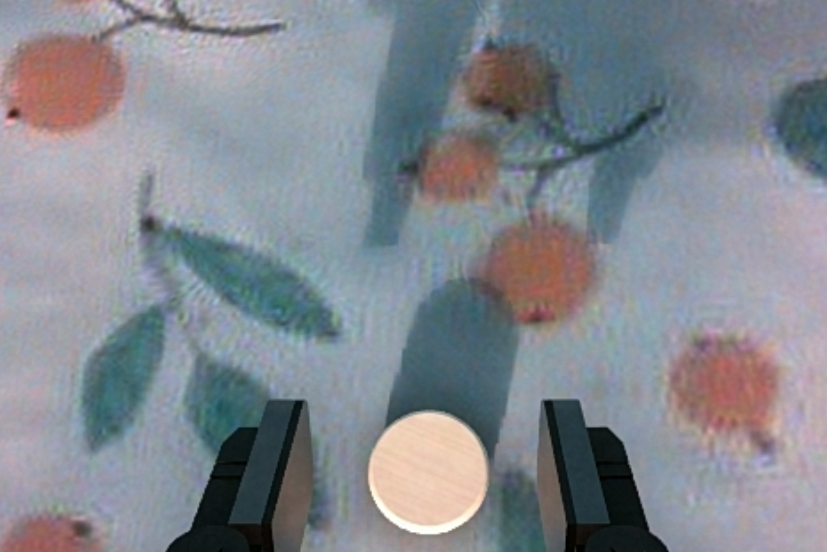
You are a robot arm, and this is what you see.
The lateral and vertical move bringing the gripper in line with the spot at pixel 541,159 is 2.7 cm right and 3.2 cm up.
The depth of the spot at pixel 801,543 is 20.0 cm.
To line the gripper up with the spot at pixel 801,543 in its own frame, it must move 3.1 cm down.
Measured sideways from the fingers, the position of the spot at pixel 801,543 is 7.9 cm right.
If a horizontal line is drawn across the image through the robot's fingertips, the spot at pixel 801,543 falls below it.
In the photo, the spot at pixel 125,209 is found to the left of the gripper.
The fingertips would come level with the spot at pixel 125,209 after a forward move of 6.2 cm.
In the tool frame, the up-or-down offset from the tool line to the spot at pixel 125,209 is 2.4 cm up.
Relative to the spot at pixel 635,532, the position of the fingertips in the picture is higher.
